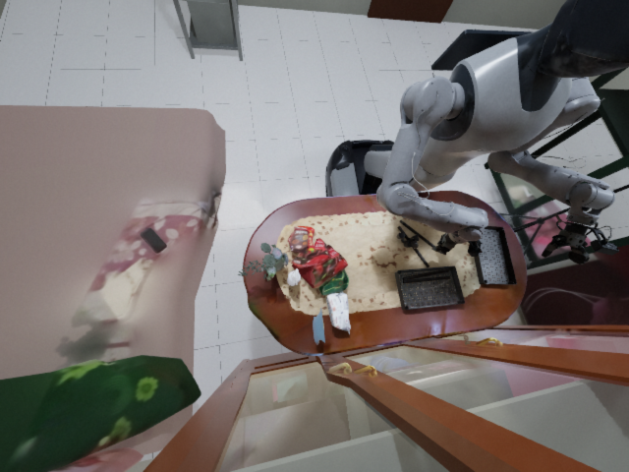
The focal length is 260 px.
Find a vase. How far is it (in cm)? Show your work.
Position in the image: (271, 262)
Opposite edges: (259, 272), (279, 248)
Size in the image = sqrt((279 - 259)^2 + (272 - 248)^2) = 31 px
Real size ≈ 10.9 cm
Distance from the camera = focal length * real size / size in the image = 260 * 10.9 / 31 = 91.4 cm
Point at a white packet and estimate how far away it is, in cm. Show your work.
Position in the image: (334, 301)
Opposite edges: (336, 293), (340, 329)
Size in the image = sqrt((340 - 336)^2 + (329 - 293)^2) = 36 px
Real size ≈ 13.6 cm
Distance from the camera = focal length * real size / size in the image = 260 * 13.6 / 36 = 98.2 cm
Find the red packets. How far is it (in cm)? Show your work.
Position in the image: (316, 275)
Opposite edges: (303, 278), (334, 249)
Size in the image = sqrt((334 - 303)^2 + (278 - 249)^2) = 42 px
Real size ≈ 17.6 cm
Distance from the camera = focal length * real size / size in the image = 260 * 17.6 / 42 = 109.0 cm
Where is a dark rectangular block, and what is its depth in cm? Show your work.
Position in the image: (156, 243)
Opposite edges: (144, 231), (163, 250)
Size in the image = sqrt((163 - 144)^2 + (250 - 231)^2) = 27 px
Real size ≈ 15.8 cm
Distance from the camera = focal length * real size / size in the image = 260 * 15.8 / 27 = 152.1 cm
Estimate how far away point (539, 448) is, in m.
0.282
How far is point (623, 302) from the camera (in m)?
1.358
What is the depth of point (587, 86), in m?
0.780
